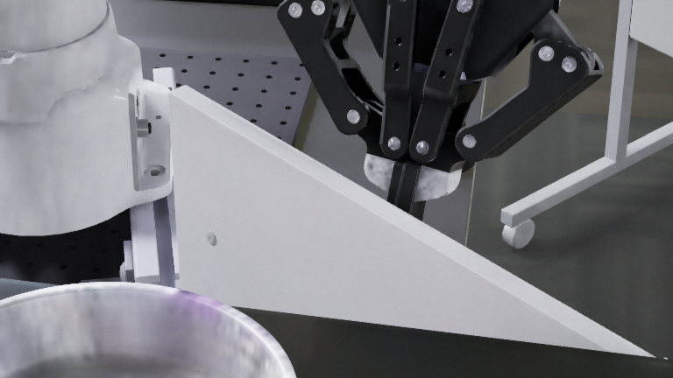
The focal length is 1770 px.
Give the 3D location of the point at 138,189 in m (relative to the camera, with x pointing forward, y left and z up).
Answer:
(1.281, 0.144, 0.000)

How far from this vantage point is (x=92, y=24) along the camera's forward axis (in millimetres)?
1210

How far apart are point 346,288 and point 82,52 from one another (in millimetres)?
563

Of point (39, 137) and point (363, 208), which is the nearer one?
point (363, 208)

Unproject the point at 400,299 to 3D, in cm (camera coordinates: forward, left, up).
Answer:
(66.3, -2.4, -4.2)

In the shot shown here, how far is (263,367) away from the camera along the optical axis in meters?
0.531

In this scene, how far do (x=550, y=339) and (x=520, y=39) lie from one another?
11.8 cm

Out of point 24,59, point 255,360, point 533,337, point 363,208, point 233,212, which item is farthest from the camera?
point 24,59

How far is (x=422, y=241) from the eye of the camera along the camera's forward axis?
0.639 metres

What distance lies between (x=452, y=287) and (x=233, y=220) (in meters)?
0.128

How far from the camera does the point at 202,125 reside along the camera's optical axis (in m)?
0.719

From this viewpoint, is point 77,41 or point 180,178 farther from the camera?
point 77,41

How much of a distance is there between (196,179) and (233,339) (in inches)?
8.06

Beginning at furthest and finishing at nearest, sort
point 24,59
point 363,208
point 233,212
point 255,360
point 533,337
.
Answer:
point 24,59 → point 233,212 → point 363,208 → point 533,337 → point 255,360

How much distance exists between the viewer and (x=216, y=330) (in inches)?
21.51

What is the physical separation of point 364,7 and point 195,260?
0.504 feet

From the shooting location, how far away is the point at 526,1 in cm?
65.0

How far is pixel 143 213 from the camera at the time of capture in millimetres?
1278

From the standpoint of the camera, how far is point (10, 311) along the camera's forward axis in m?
0.550

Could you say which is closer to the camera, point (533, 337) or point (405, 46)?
point (533, 337)

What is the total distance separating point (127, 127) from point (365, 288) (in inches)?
23.83

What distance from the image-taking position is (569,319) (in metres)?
0.600

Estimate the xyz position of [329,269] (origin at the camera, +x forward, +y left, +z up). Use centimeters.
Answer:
(69.1, 0.3, -3.2)
